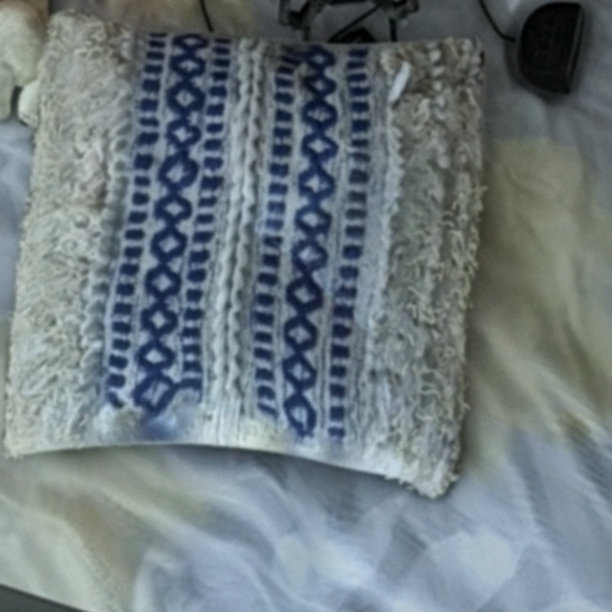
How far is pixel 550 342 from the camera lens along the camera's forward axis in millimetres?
4555

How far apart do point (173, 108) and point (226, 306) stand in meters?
0.235

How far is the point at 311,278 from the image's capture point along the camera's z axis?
4481 millimetres

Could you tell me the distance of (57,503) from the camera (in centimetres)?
450.6

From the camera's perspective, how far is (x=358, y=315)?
176.28 inches

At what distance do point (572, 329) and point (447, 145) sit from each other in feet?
0.767

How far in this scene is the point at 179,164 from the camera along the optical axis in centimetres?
454.0

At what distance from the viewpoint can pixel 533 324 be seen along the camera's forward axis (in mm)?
4566

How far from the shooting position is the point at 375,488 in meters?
4.502

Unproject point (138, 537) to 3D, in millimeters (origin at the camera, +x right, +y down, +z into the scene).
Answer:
(-173, 239, 4477)

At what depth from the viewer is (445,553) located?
14.652 feet

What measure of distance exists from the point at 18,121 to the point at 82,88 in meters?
0.142

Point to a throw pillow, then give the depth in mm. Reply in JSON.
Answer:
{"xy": [196, 209], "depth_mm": 4518}

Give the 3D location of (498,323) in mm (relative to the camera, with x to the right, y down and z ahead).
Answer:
(203, 18, 4571)

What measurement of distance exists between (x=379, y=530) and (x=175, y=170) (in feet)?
1.422

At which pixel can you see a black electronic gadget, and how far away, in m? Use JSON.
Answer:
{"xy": [553, 40], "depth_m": 4.668}
